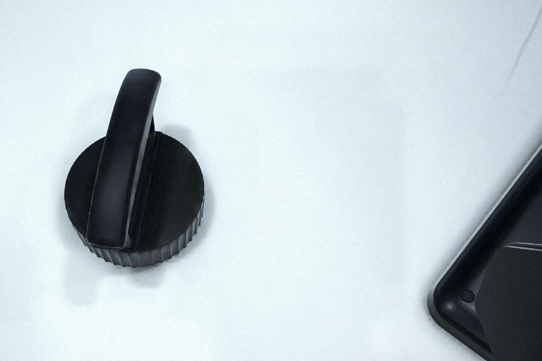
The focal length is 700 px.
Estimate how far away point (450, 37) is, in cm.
40.4
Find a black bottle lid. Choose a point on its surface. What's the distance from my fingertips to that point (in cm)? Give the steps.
Where the fingertips would meet: pixel (203, 272), depth ≈ 9.1 cm
Black bottle lid: pixel (146, 191), depth ≈ 33.8 cm
Ahead = object depth - fingertip depth = 33.8 - 9.1 = 24.7 cm
Right of the fingertips ≈ -2.1 cm
Down from the fingertips ≈ -1.2 cm
Total distance = √(ahead² + right² + down²) = √(24.7² + (-2.1)² + (-1.2)²) = 24.8 cm
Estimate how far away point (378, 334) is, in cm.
32.5
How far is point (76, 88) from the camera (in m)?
0.398
